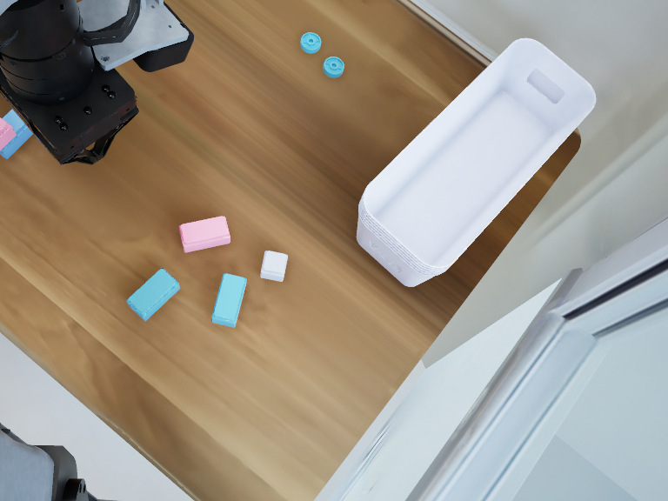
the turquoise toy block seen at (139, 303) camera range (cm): 60
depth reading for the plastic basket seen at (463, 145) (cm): 68
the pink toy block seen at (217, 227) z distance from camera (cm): 63
